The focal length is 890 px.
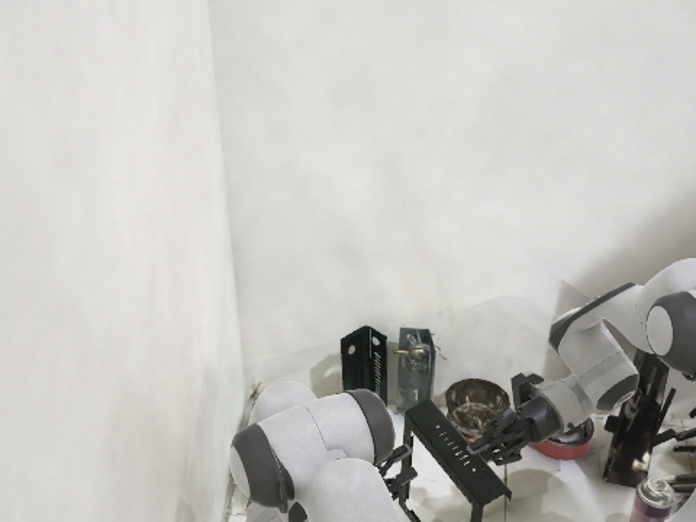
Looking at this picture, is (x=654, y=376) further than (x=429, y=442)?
Yes

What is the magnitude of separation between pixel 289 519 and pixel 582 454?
924 millimetres

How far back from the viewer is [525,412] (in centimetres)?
162.1

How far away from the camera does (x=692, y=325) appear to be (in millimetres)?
1169

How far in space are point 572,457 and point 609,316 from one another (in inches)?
25.12

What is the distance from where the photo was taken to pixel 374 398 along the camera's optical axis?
115.4 centimetres

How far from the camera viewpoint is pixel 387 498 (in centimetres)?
105.6

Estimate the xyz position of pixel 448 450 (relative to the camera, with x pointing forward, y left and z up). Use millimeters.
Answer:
(1614, -182, -342)

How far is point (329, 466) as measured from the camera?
3.488ft

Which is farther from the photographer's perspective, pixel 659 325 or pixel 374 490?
pixel 659 325

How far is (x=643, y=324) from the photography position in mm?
1358

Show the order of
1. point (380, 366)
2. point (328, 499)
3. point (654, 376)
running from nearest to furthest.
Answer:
1. point (328, 499)
2. point (654, 376)
3. point (380, 366)

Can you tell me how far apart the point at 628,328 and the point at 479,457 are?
1.217 ft

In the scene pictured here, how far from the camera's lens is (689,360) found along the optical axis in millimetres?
1175

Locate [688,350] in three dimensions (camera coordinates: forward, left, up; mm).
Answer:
(1170, -442, -116)

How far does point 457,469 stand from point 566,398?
23.9 centimetres

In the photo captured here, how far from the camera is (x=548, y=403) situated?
1627 millimetres
